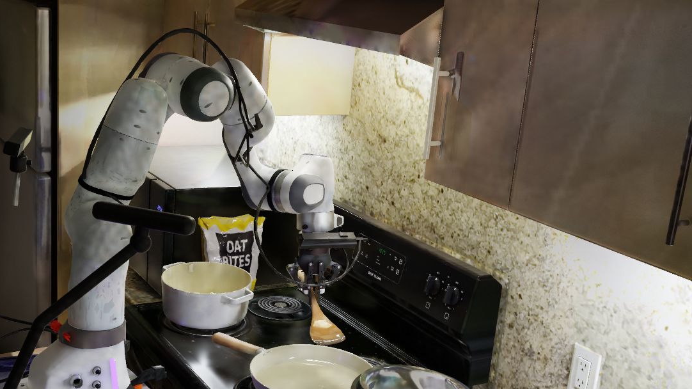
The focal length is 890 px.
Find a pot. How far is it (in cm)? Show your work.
Position in the image: (224, 304)
Edge pixels: (162, 295), (253, 295)
Size in the image = 253 - 162 = 91 px
True size ≈ 24.2 cm
Depth = focal length · true size / size in the image = 890 · 24.2 / 91 = 236.7 cm
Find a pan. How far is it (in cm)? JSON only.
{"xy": [300, 381], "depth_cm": 204.2}
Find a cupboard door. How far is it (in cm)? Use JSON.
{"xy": [477, 36], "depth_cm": 168.8}
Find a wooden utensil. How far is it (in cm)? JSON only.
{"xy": [318, 332], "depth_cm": 205.2}
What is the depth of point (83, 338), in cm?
173.9
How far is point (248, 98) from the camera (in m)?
1.79
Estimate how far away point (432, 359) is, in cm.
223.3
